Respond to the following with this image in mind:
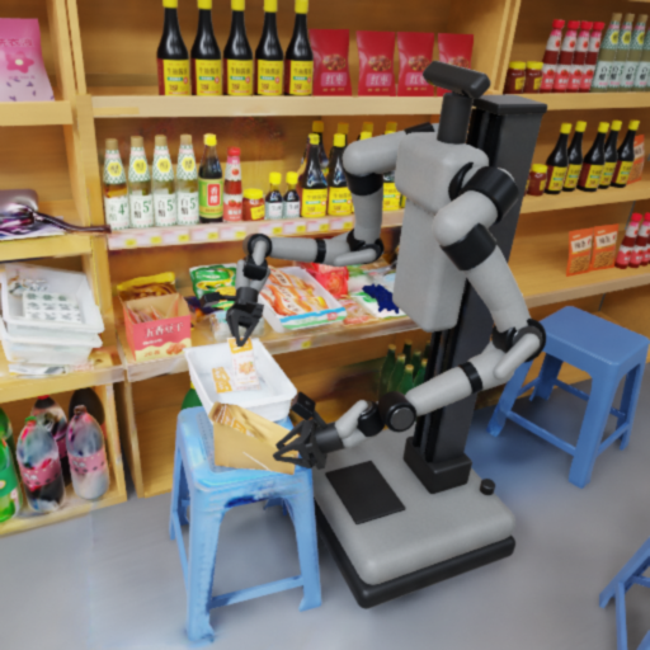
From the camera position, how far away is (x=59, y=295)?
5.640 ft

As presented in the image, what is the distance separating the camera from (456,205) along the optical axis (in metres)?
1.129

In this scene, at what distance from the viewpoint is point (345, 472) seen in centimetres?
176.0

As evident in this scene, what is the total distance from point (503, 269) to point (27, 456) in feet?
4.312

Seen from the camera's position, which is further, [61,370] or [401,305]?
[61,370]

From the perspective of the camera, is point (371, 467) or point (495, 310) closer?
point (495, 310)

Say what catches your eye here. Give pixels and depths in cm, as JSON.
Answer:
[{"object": "white display tray", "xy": [315, 287], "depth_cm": 203.3}, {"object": "light blue plastic stool", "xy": [191, 450], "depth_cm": 143.8}, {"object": "soda bottle", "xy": [88, 466], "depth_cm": 175.4}, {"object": "small soy sauce bottle", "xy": [276, 201], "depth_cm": 175.1}]

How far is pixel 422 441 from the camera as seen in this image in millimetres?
1712

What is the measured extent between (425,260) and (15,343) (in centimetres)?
100.3

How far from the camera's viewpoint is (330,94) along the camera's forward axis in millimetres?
1736

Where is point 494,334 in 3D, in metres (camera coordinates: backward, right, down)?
(-1.238, 0.337, 0.019)

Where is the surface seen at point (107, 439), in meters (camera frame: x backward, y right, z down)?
(-1.888, -0.661, 0.349)

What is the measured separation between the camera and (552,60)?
1.991 metres

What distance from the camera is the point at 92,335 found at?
63.11 inches

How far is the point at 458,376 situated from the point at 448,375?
0.065ft

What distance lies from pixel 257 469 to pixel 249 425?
0.323 feet

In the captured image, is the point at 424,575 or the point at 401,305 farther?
the point at 424,575

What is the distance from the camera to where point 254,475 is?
54.35 inches
